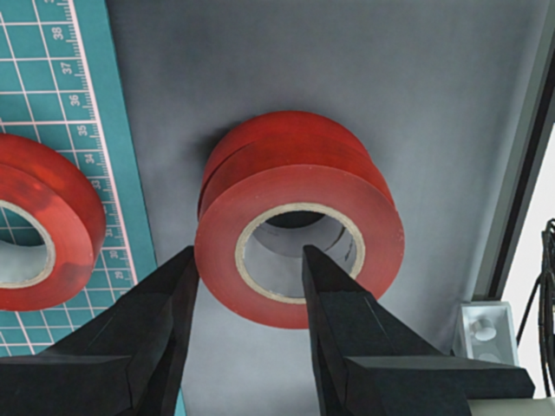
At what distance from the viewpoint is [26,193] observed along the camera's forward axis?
15.6cm

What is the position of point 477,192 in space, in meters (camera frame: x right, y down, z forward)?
(0.069, -0.005, 0.183)

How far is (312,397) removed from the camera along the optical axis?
0.245 m

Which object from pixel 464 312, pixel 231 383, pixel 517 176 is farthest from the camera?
pixel 231 383

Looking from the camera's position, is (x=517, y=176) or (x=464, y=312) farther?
(x=464, y=312)

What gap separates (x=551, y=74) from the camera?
6.36 inches

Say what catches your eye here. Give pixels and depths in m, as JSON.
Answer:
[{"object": "red tape roll", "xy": [273, 188], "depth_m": 0.137}]

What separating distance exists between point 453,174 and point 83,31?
12.4cm

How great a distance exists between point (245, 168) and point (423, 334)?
126 millimetres

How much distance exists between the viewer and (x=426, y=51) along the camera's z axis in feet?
0.508

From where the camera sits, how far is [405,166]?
0.177 metres

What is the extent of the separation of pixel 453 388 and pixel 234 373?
0.558ft

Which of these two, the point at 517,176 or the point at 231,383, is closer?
the point at 517,176

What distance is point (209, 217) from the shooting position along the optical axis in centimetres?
14.2

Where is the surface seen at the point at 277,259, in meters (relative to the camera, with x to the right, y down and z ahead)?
(0.000, 0.017, 0.171)

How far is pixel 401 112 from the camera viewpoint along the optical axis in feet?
0.543

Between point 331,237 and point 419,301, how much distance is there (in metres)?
0.061

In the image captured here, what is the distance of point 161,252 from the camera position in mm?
196
